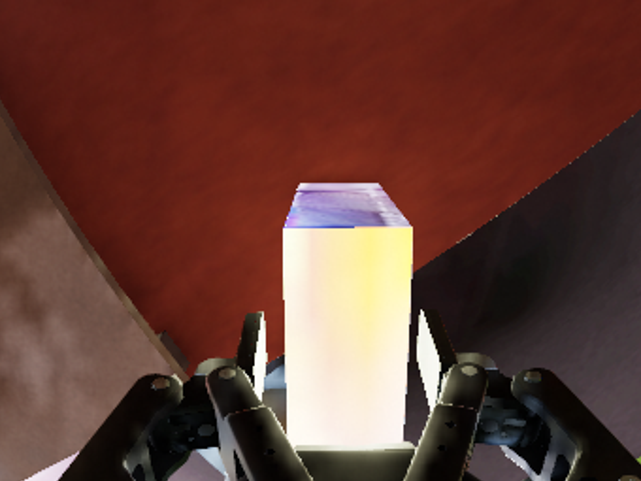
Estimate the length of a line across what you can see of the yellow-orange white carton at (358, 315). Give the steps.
Physical span ≈ 4.2 cm
Opposite edges: (285, 315), (409, 315)
Span in the image = 409 - 285 = 124 px
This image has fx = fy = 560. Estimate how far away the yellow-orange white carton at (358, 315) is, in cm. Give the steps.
Depth = focal length * physical span / span in the image = 560 * 4.2 / 124 = 19.0 cm
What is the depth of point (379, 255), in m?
0.183
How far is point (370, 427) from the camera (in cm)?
19.1
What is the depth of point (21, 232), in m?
0.259
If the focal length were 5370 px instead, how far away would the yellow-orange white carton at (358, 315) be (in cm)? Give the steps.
Depth = focal length * physical span / span in the image = 5370 * 4.2 / 124 = 181.9 cm
